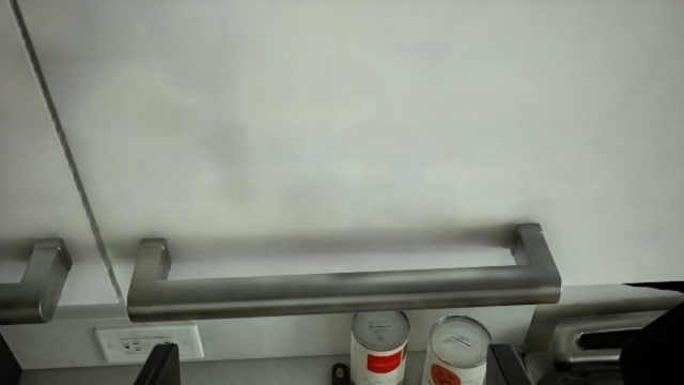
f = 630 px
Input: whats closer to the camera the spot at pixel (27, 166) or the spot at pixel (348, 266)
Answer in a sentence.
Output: Of the spot at pixel (27, 166) and the spot at pixel (348, 266), the shallower in depth is the spot at pixel (27, 166).
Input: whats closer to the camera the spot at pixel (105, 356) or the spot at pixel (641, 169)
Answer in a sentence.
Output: Of the spot at pixel (105, 356) and the spot at pixel (641, 169), the shallower in depth is the spot at pixel (641, 169).
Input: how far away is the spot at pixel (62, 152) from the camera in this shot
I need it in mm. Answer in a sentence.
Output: Along the camera's viewing axis, the spot at pixel (62, 152) is 236 mm out.
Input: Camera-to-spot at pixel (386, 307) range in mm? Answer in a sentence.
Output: The spot at pixel (386, 307) appears at a camera distance of 251 mm.
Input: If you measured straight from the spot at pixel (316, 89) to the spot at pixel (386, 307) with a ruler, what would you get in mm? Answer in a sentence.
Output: The segment joining the spot at pixel (316, 89) and the spot at pixel (386, 307) has a length of 91 mm.
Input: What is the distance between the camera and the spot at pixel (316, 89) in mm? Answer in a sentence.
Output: From where the picture was taken, the spot at pixel (316, 89) is about 224 mm away.
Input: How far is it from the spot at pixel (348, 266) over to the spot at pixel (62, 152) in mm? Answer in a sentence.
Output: The vector from the spot at pixel (348, 266) to the spot at pixel (62, 152) has a length of 129 mm.
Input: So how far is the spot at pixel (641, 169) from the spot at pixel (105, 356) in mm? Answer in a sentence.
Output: A string stretched from the spot at pixel (641, 169) to the spot at pixel (105, 356) would measure 741 mm.
